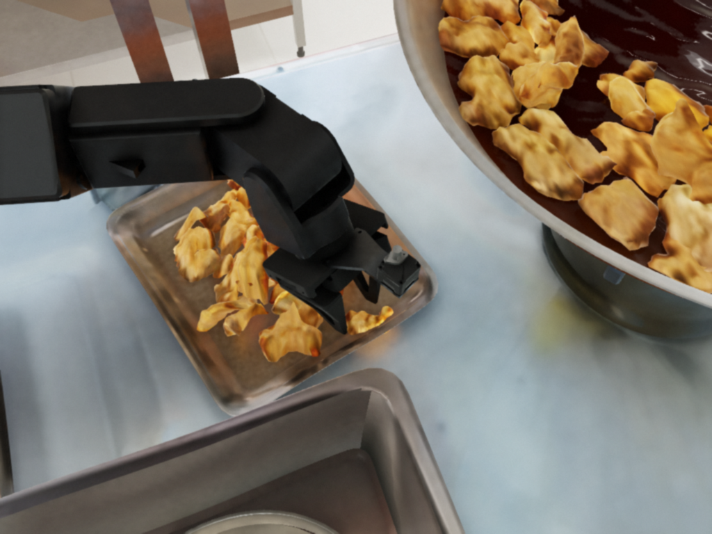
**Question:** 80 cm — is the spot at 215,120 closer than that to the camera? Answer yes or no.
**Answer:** yes

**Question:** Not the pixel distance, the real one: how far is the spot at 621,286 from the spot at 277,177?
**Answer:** 33.1 cm

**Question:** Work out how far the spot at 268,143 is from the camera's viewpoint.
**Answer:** 53.6 cm

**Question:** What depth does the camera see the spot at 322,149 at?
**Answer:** 54.3 cm

